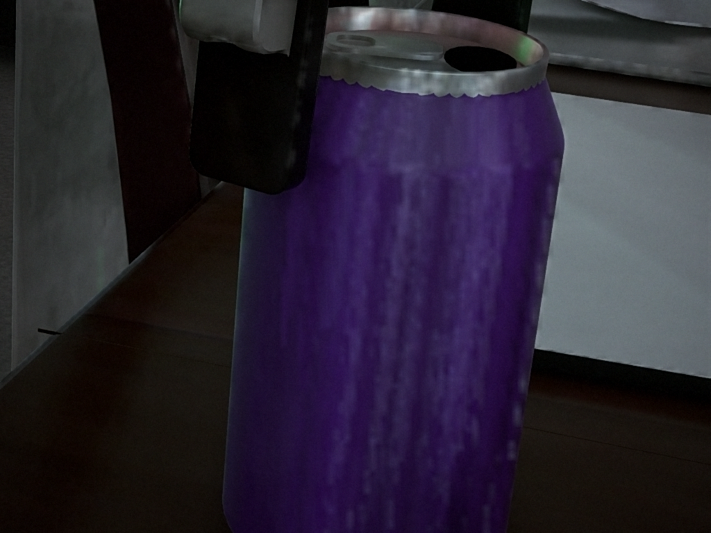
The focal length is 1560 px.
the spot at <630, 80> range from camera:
0.810 metres
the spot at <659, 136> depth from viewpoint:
0.688 metres
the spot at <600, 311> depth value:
0.495 metres
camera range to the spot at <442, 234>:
0.302 metres
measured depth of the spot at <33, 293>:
1.382 metres
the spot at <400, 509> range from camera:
0.324 metres
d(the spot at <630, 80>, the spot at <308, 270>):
0.532 metres
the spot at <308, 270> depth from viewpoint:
0.310 metres
